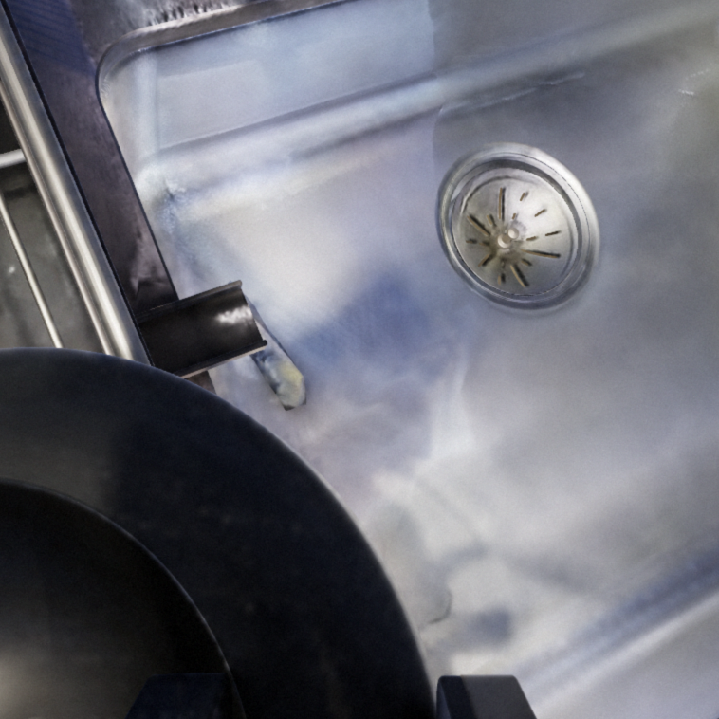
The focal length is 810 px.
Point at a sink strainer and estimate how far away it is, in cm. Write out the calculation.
Position in the image: (527, 232)
Opposite edges: (466, 183), (563, 280)
Span in pixels = √((563 − 466)² + (280 − 183)²) = 137 px
True span ≈ 9.7 cm
Depth = focal length × true span / span in pixels = 810 × 9.7 / 137 = 57.4 cm
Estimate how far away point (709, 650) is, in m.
0.438
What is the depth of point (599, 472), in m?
0.528
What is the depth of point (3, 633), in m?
0.089
